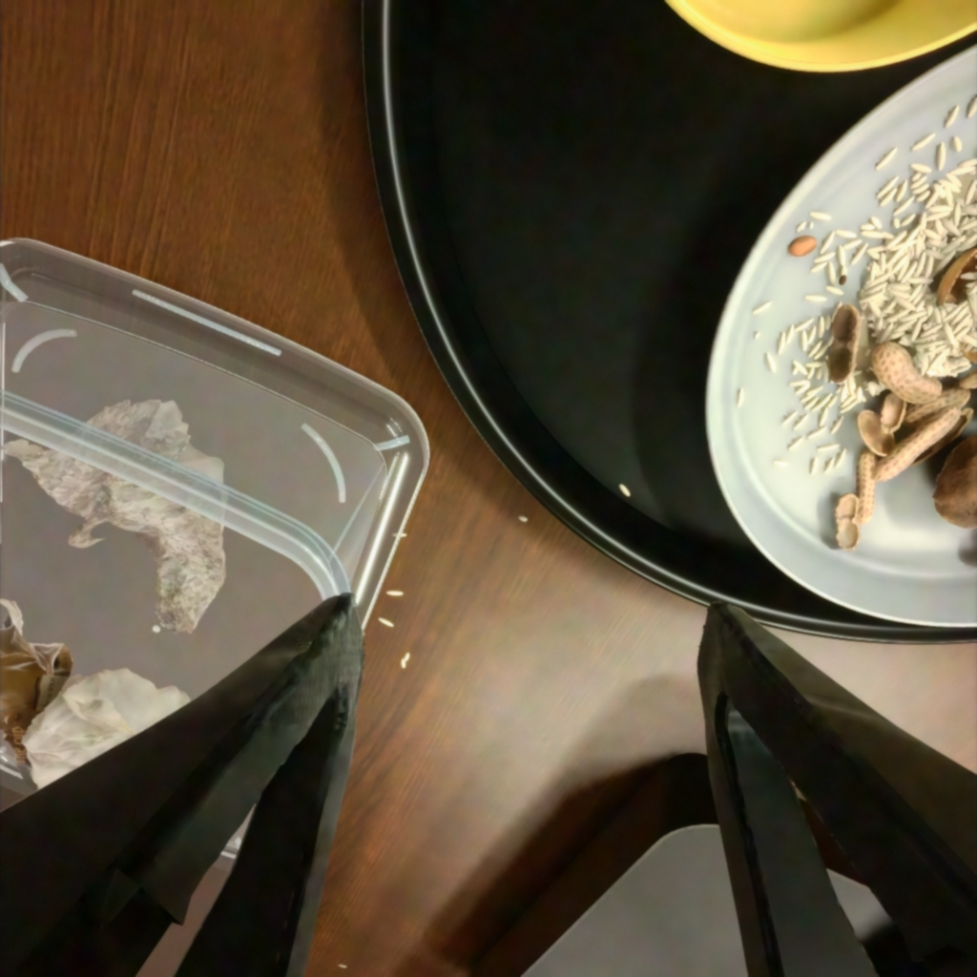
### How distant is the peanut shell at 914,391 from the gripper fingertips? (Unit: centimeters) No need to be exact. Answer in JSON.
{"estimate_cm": 18}

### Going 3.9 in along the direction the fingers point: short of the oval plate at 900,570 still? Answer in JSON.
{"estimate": true}

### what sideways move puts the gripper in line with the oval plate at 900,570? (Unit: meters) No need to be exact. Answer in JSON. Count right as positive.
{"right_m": 0.14}

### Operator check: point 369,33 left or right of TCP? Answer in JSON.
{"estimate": "left"}

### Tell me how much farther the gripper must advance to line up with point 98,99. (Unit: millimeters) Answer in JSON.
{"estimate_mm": 171}

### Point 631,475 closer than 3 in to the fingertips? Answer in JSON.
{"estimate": false}

